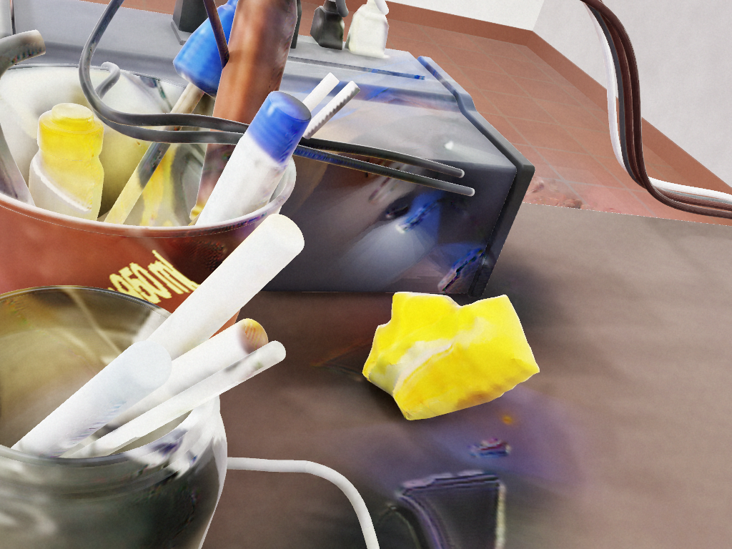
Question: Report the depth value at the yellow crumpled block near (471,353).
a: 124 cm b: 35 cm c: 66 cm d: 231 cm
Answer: b

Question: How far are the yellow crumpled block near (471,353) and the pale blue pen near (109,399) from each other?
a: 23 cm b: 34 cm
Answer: a

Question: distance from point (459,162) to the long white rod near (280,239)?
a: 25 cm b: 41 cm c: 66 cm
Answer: a

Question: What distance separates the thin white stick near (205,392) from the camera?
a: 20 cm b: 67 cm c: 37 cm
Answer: a

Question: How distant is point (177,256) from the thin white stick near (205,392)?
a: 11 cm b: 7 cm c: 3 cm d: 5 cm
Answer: b

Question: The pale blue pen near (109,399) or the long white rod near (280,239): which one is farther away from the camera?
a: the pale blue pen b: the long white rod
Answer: b

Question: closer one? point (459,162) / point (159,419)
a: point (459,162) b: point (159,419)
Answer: b

